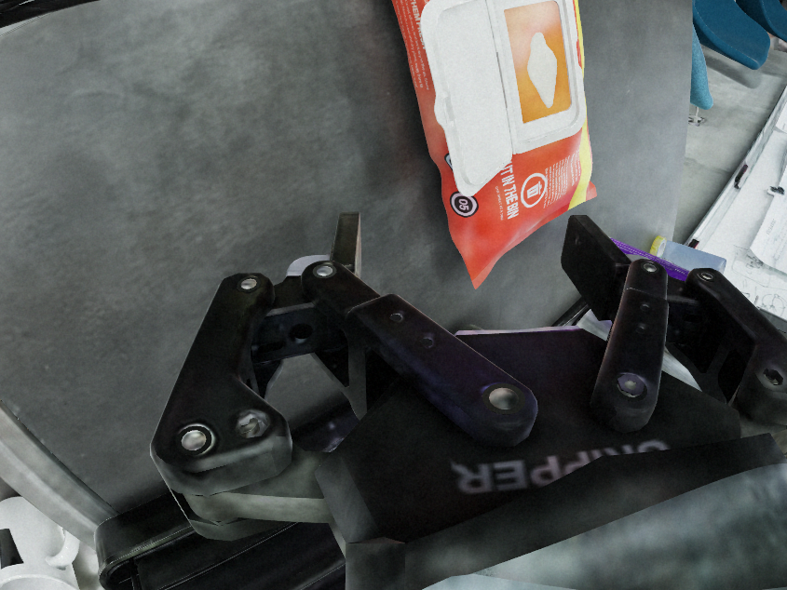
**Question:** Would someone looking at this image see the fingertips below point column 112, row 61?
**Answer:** yes

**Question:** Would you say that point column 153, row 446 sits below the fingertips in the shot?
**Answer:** yes

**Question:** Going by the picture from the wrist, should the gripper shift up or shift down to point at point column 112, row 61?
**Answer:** up

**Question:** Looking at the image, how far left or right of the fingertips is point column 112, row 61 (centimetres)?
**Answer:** 15.3 centimeters to the left

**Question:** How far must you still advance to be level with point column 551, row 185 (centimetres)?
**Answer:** 14.5 centimeters

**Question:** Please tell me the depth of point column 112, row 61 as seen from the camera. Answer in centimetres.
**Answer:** 17.5 centimeters

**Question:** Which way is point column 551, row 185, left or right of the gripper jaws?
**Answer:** right

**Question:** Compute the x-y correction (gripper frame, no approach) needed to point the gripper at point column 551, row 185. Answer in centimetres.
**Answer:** 9.5 centimeters to the right, then 3.8 centimeters down

